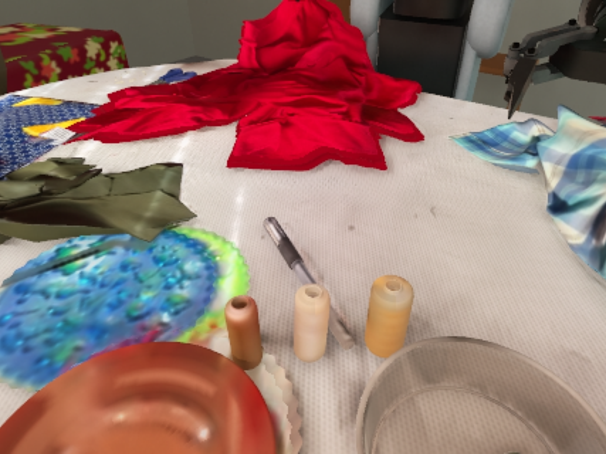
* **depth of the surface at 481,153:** 19.5 inches
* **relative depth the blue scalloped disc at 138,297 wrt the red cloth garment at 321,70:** -14.7 inches
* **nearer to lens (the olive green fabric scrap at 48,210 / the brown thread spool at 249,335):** the brown thread spool
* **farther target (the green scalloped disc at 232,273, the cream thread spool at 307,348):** the green scalloped disc
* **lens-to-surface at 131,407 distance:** 9.1 inches
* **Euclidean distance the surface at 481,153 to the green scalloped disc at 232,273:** 13.9 inches
